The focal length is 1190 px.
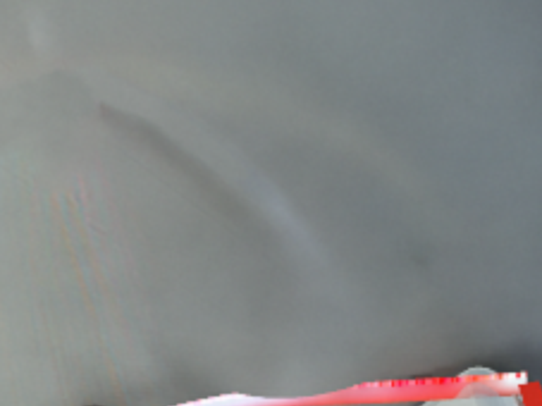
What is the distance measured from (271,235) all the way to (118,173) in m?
0.026

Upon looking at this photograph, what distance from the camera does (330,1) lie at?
171 millimetres

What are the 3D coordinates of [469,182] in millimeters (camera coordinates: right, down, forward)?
(30, -3, 184)

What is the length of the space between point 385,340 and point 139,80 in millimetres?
60

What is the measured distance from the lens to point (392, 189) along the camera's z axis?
18.5 cm

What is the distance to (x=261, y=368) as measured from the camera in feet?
0.654

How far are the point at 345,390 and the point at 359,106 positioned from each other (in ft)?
0.168

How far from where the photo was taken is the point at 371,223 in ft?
0.614

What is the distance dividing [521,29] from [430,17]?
13mm

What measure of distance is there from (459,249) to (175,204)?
45 mm

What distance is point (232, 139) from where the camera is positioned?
0.591 feet

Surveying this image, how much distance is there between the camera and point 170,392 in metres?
0.201

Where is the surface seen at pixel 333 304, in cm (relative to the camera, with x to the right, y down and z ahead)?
(1.0, 1.6, 19.4)

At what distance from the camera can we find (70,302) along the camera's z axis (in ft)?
0.632

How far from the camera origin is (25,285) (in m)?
0.191

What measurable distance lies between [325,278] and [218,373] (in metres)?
0.025

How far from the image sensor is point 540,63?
0.176 metres

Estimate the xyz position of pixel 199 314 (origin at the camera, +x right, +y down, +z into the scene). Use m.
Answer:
(-0.012, 0.018, 0.194)
